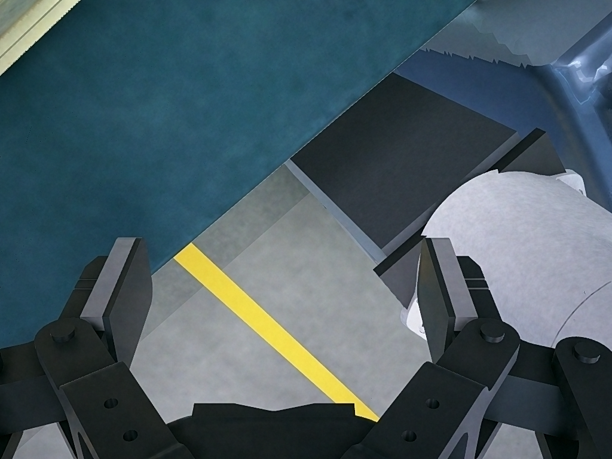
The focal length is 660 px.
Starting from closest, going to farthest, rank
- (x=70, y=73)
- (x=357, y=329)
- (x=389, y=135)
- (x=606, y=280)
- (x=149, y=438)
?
(x=149, y=438)
(x=70, y=73)
(x=606, y=280)
(x=389, y=135)
(x=357, y=329)

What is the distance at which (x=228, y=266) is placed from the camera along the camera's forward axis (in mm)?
1339

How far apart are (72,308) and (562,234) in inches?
14.51

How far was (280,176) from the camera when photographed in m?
1.29

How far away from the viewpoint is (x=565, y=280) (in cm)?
41.4

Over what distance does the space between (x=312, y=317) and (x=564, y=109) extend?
953 mm

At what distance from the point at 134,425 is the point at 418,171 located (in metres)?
0.46

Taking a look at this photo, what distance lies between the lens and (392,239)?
0.51m

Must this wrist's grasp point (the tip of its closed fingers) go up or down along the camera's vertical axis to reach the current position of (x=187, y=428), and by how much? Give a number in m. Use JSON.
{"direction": "down", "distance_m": 0.028}

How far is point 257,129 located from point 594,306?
0.24 metres

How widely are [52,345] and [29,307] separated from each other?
1.034ft

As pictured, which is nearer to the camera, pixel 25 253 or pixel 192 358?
pixel 25 253

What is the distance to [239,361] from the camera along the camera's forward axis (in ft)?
4.77

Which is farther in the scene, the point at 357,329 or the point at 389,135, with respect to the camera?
the point at 357,329

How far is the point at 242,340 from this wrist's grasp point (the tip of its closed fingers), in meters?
1.27

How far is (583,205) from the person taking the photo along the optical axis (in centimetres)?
48.4

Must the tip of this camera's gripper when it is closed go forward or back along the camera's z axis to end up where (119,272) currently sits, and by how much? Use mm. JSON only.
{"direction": "back", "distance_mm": 25}

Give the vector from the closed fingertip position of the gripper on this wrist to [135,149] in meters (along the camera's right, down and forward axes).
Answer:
(-0.100, -0.058, 0.219)

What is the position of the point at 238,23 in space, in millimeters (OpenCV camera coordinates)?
(-41, -125, 397)

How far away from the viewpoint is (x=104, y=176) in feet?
1.33

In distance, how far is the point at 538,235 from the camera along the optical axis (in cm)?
44.9

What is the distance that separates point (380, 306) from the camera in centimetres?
153.3

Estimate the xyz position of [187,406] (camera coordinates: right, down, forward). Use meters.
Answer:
(-0.262, 0.392, 1.455)

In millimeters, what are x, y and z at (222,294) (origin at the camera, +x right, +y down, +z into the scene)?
(-173, 135, 1363)

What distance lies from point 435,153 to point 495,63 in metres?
0.16

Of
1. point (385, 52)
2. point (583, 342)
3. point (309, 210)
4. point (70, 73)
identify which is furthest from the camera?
point (309, 210)

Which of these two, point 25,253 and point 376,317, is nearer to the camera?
point 25,253
